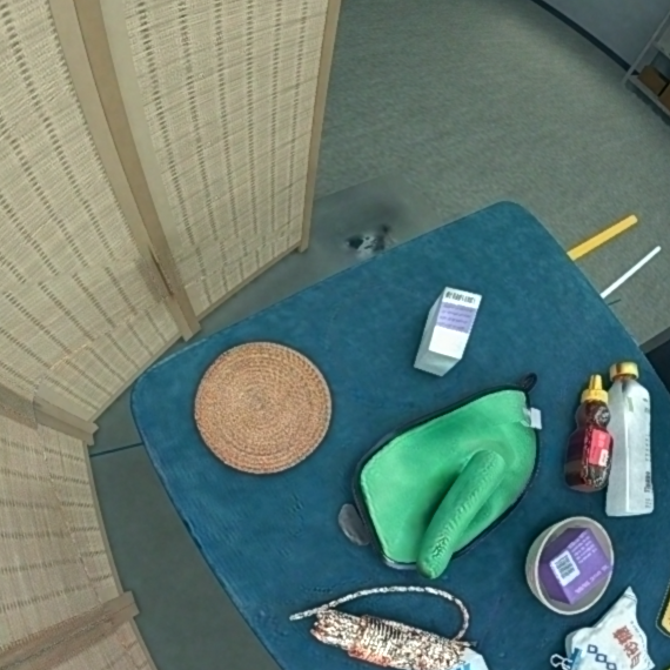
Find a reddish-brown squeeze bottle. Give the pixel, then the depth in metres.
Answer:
[584, 467], 0.449 metres

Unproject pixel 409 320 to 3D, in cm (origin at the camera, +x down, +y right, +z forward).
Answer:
(-1.9, 9.8, 55.7)

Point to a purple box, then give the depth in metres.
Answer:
[569,571], 0.368 metres

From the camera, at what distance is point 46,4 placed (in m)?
0.324

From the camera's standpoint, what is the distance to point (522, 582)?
1.404 feet

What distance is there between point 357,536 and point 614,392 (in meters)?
0.403

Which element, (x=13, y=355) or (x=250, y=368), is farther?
(x=13, y=355)

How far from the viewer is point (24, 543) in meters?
0.601

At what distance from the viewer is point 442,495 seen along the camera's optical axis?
0.450m

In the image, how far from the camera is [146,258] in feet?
2.837

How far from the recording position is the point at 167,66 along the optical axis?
54.8cm

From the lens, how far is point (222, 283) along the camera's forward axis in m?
1.224

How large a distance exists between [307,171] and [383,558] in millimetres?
984

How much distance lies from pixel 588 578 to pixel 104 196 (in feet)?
2.964

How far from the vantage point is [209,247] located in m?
1.037

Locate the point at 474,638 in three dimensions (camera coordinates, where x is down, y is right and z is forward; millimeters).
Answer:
(357, 157, 395)

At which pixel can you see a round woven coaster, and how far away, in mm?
(242, 388), 486 mm

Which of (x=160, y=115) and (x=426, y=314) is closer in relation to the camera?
(x=426, y=314)

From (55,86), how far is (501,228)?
0.710 metres

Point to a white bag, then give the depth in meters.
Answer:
(603, 662), 0.342 meters

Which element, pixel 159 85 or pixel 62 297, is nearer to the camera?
pixel 159 85
